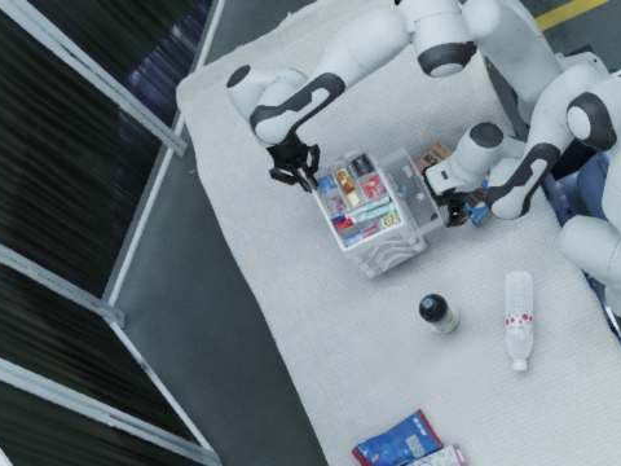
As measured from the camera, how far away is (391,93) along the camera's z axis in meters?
4.36

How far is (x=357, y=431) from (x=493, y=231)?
55.8cm

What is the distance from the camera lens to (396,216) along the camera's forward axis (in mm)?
4066

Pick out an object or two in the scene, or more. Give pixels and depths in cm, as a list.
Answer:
- dark bottle (445, 322): 407.6 cm
- blue bag (397, 443): 410.2 cm
- clear plastic water bottle (520, 346): 405.6 cm

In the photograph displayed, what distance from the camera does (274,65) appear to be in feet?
14.66

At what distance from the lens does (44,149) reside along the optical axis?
4.55 meters

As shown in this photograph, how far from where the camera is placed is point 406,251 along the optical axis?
4218 millimetres

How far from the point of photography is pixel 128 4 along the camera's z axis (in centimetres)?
477.7

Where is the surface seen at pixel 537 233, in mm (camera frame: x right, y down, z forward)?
(520, 1, 4170)

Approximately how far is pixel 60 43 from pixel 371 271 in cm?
97.3

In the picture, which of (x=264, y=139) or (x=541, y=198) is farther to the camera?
(x=541, y=198)

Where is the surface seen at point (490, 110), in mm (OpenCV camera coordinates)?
(424, -288, 4279)

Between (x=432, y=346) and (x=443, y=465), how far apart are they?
284 mm

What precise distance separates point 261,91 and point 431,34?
448 millimetres

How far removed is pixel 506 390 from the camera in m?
4.10

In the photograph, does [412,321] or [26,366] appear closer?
[26,366]

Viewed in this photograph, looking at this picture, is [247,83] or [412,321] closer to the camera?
[247,83]

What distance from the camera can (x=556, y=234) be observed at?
13.637ft
